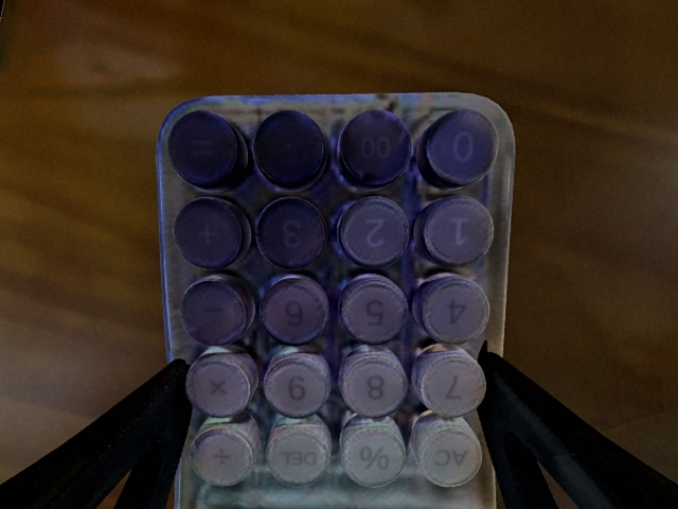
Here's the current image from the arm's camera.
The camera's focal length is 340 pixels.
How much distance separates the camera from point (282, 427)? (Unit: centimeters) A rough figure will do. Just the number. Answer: 9
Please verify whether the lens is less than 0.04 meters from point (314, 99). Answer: Nope.
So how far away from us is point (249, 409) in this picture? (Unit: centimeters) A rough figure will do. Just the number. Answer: 10
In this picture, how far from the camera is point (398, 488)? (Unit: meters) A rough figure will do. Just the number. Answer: 0.10
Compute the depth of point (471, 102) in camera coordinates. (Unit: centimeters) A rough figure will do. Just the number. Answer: 9
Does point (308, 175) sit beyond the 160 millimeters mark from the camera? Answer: Nope.
